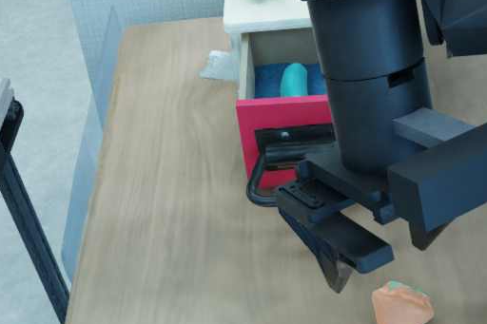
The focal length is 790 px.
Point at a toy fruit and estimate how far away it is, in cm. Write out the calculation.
Pixel: (403, 313)
Endpoints: (375, 317), (429, 302)
Size in pixels = √((429 - 375)² + (317 - 302)²) = 56 px
True size ≈ 3.8 cm
Distance from the camera = focal length · true size / size in pixels = 790 · 3.8 / 56 = 53.6 cm
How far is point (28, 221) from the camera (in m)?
0.879
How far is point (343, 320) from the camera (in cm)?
56.0
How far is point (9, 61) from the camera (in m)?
2.085
